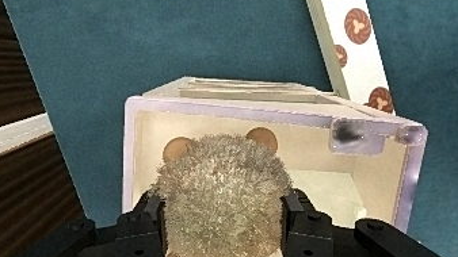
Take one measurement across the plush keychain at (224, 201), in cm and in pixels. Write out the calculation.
Real size: about 5.1 cm
Endpoints: (164, 209), (288, 194)
Size in the image = sqrt((288 - 164)^2 + (209 - 194)^2) = 125 px
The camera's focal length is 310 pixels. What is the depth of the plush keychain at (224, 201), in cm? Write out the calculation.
Depth = focal length * real size / size in the image = 310 * 5.1 / 125 = 12.6 cm
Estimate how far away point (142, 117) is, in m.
0.179
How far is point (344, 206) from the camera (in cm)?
15.0
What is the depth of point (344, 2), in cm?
30.6
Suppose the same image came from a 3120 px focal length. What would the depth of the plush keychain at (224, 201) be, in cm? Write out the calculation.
Depth = focal length * real size / size in the image = 3120 * 5.1 / 125 = 127.3 cm
